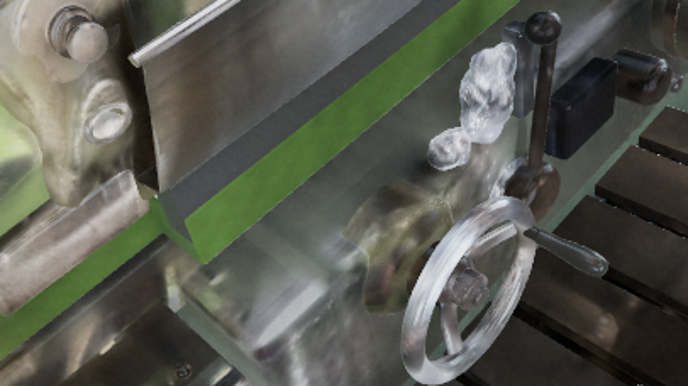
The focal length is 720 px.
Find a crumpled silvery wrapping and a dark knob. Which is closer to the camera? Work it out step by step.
Crumpled silvery wrapping: pixel (485, 90), depth: about 75.8 cm
Dark knob: pixel (644, 80), depth: about 91.1 cm
Compare the depths: 75.8 < 91.1
Answer: crumpled silvery wrapping
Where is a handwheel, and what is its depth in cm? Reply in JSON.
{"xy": [448, 288], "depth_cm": 72.0}
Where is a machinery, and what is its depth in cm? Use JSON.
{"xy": [36, 73], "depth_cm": 52.4}
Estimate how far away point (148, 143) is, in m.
0.623
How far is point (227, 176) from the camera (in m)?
0.660
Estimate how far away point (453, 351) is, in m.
0.758
